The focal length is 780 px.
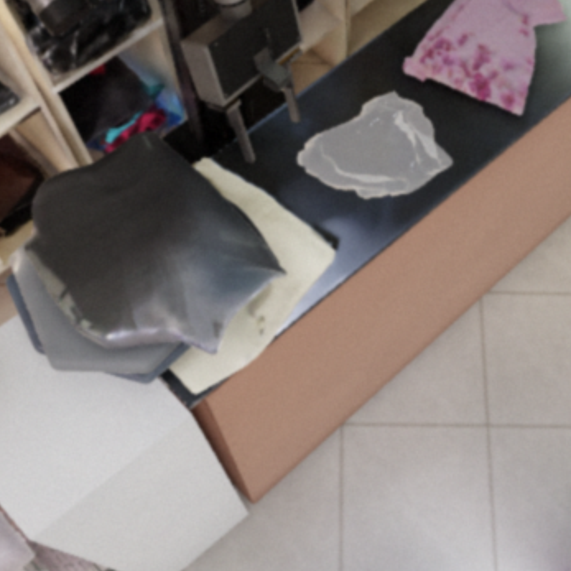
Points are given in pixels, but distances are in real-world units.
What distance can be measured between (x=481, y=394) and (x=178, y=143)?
1121mm

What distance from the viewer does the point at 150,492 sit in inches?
54.51

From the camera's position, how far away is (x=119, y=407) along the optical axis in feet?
4.06

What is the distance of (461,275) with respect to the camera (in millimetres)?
1934

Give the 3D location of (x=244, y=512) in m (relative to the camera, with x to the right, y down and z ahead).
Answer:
(-0.110, 0.615, 2.085)

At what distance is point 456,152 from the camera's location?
4.534 ft

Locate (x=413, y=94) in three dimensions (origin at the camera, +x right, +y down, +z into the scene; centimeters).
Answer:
(23.5, -34.3, 143.7)

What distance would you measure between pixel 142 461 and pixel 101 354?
0.19 metres

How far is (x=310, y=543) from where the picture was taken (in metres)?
2.10

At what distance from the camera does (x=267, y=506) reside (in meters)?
2.15

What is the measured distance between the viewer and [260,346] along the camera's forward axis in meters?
1.24

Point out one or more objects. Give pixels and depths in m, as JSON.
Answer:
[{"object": "clear plastic bag", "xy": [334, 157], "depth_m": 1.372}]

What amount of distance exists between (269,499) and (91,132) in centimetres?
110.0

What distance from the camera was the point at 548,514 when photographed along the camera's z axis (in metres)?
2.09

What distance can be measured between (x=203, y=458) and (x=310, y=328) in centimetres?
33.0
